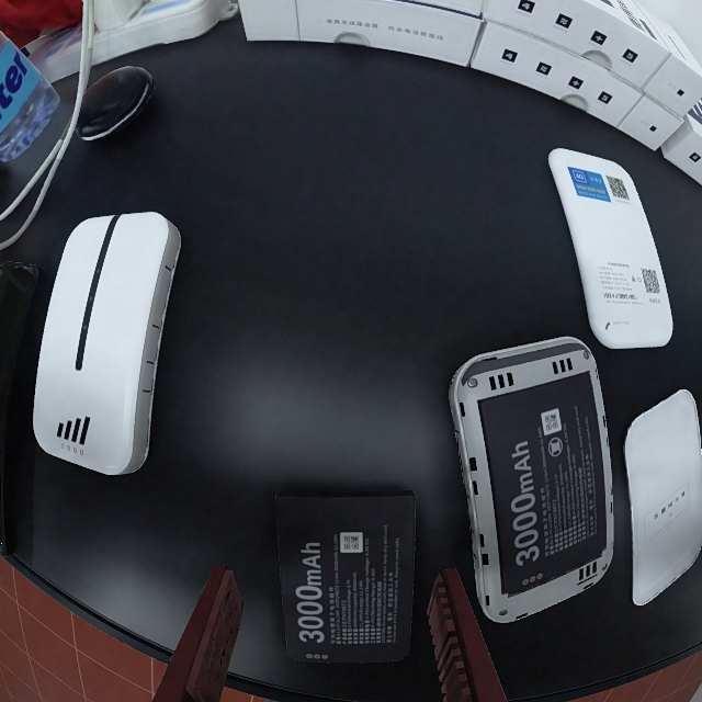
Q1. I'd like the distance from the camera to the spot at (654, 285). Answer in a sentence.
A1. The depth of the spot at (654, 285) is 126 mm.

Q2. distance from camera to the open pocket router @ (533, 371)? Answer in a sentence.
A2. The open pocket router @ (533, 371) sits 110 mm from the camera.

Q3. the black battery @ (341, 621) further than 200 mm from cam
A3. nope

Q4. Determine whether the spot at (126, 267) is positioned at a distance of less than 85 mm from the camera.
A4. nope

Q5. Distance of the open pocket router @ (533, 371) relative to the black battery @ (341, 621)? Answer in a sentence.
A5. The real-world distance between the black battery @ (341, 621) and the open pocket router @ (533, 371) is approximately 115 mm.

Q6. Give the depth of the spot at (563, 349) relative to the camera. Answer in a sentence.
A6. Measured from the camera, the spot at (563, 349) is 112 mm away.

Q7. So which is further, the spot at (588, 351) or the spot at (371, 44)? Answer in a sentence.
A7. Between the spot at (588, 351) and the spot at (371, 44), the greater distance from the camera belongs to the spot at (371, 44).

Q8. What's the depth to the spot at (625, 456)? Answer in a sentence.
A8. The image puts the spot at (625, 456) at a depth of 115 mm.

